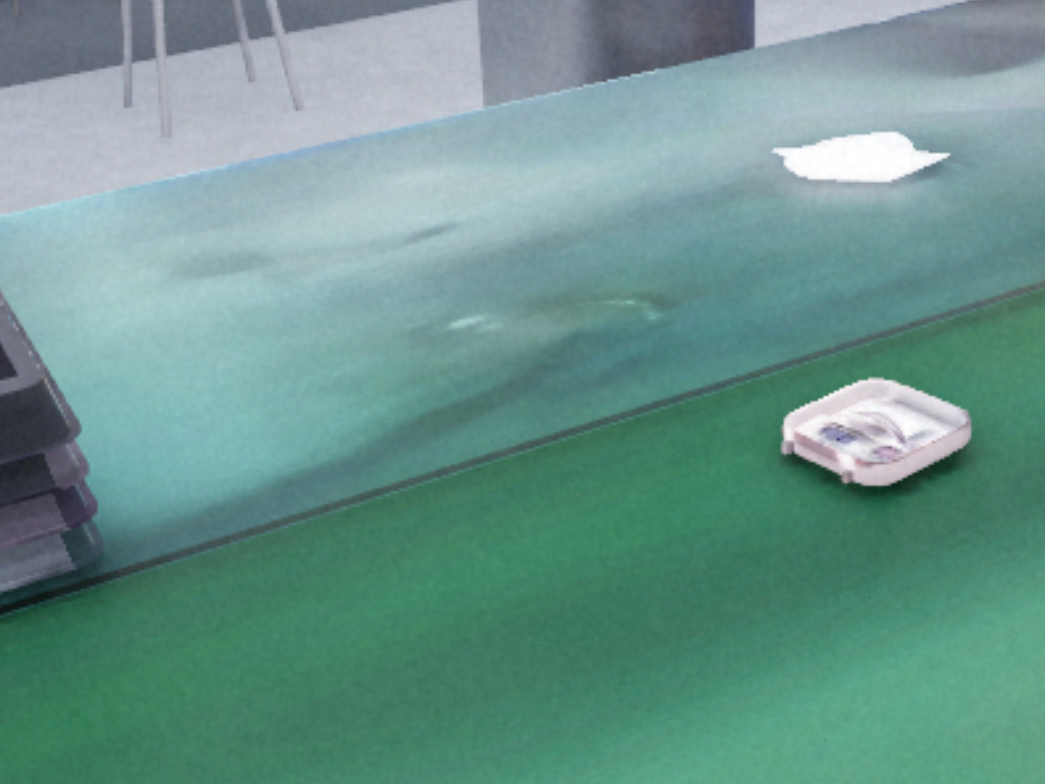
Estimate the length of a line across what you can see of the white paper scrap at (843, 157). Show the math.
Physical span: about 6.6 cm
Endpoints: (787, 157), (944, 157)
Apparent span = 944 - 787 = 157 px
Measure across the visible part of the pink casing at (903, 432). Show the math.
Physical span: about 5.2 cm
Endpoints: (783, 432), (971, 432)
Apparent span = 971 - 783 = 188 px
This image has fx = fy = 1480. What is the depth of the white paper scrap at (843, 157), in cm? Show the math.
Depth = focal length * physical span / apparent span = 1480 * 6.6 / 157 = 62.2 cm
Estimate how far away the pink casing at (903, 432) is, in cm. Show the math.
Depth = focal length * physical span / apparent span = 1480 * 5.2 / 188 = 40.9 cm
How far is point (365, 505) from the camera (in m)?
0.432
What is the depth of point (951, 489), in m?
0.412
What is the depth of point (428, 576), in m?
0.396
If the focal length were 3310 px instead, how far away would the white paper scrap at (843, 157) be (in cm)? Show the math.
Depth = focal length * physical span / apparent span = 3310 * 6.6 / 157 = 139.1 cm
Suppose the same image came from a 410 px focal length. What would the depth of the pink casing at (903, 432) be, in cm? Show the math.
Depth = focal length * physical span / apparent span = 410 * 5.2 / 188 = 11.3 cm
